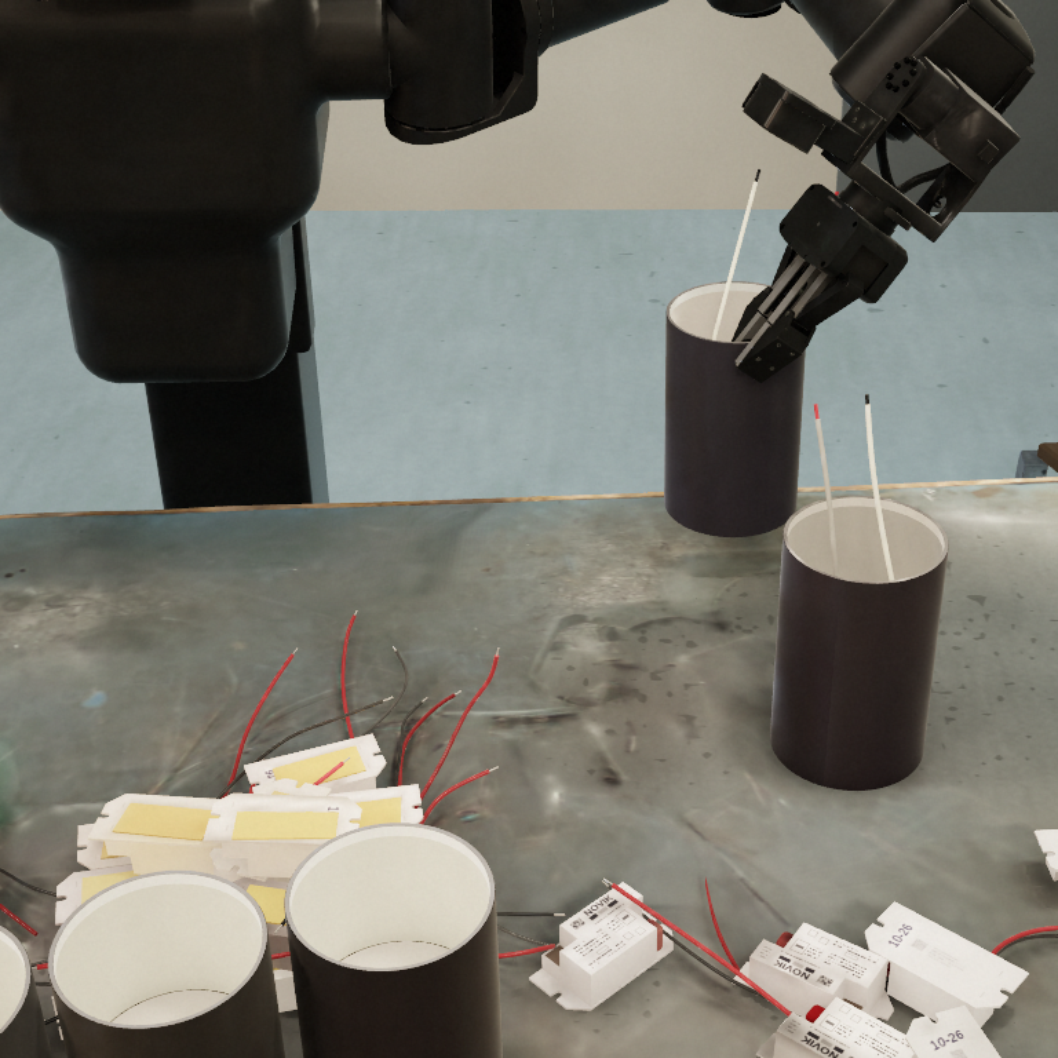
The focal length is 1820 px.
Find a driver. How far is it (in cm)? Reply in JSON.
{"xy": [818, 967], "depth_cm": 103.6}
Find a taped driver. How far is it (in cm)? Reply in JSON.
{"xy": [387, 812], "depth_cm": 115.5}
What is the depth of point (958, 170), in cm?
129.5
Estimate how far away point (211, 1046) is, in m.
0.847
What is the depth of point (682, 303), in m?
1.379
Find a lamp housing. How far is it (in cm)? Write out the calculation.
Pixel: (430, 905)
Edges: (289, 946), (496, 938)
Span in pixels = sqrt((496 - 289)**2 + (946 - 938)**2) = 207 px
Actual span ~ 10.1 cm
Depth = focal length * actual span / span in pixels = 1820 * 10.1 / 207 = 88.8 cm
